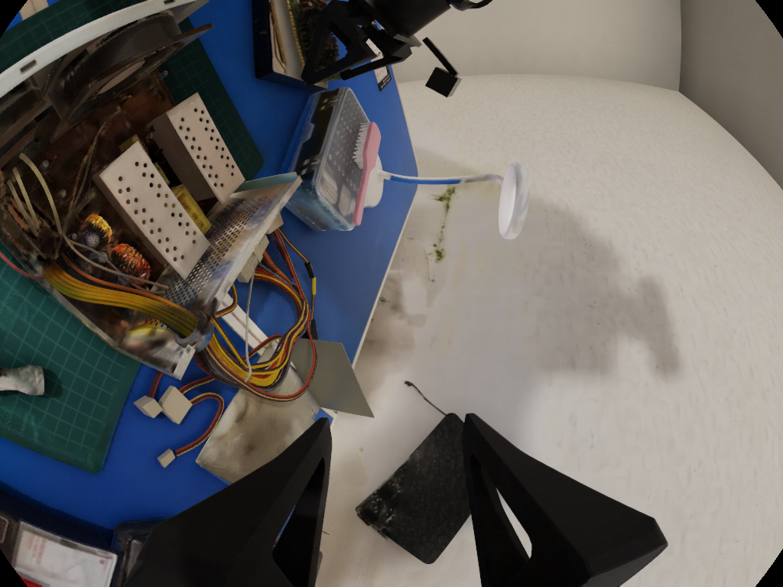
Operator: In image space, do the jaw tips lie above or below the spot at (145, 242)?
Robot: In the image, the jaw tips are below the spot at (145, 242).
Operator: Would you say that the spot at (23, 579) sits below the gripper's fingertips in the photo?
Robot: Yes.
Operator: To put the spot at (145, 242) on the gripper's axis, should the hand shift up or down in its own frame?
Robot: The gripper should go up.
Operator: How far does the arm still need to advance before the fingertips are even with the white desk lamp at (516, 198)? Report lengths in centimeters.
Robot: 27.7 centimeters.
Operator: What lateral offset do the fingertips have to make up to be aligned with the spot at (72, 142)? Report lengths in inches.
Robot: 6.9 inches to the left, roughly.
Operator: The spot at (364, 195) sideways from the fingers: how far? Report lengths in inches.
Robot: Looks like 1.2 inches to the left.
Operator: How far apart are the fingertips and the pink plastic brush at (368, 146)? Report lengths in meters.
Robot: Roughly 0.311 meters.
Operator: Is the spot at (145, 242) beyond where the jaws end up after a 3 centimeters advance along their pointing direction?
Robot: yes
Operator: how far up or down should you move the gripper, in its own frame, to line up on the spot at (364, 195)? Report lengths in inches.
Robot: Shift 2.6 inches up.
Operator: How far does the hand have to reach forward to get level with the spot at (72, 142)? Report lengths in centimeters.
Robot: Still 3.8 centimeters.
